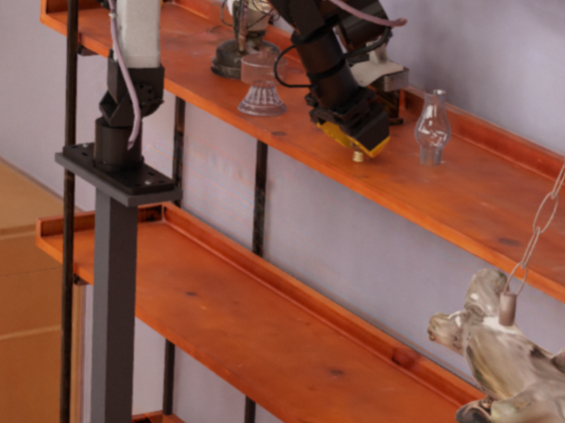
how far is it the glass chimney at (431, 149) to the spot at pixel (375, 6)
Report lengths in cm. -> around 23 centimetres
please estimate depth for the glass chimney at (431, 149)
Report lengths in cm. -> around 316 centimetres
Work out how far the spot at pixel (129, 215) is from the camera's viewpoint. Report lengths in cm. -> around 307 centimetres
Need depth of the spot at pixel (375, 6) from the camera. Report lengths in cm. -> around 306 centimetres
What's the distance to the spot at pixel (116, 420) from the camera position? Report lengths in cm. -> around 316 centimetres
Where along the depth axis is the clear glass oil lamp at (261, 68), counting from the camera? Report lengths in cm. -> around 334 centimetres
How far from the camera would you say the spot at pixel (503, 332) is? Report lengths in cm. -> around 270 centimetres
